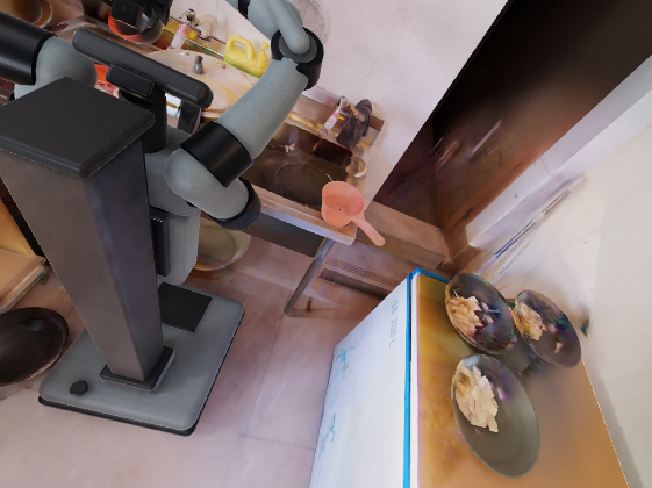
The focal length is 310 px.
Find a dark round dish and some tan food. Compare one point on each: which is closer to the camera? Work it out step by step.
Dark round dish: at (41, 339), depth ≈ 113.0 cm
Tan food: at (464, 308), depth ≈ 89.9 cm
Depths: 89.9 < 113.0
Closer: tan food
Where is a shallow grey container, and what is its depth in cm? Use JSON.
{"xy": [504, 459], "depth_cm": 70.0}
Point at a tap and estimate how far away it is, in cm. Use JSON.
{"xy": [180, 33], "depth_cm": 103.7}
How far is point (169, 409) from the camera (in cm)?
101.4
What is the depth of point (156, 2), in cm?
63.6
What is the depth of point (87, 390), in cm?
96.2
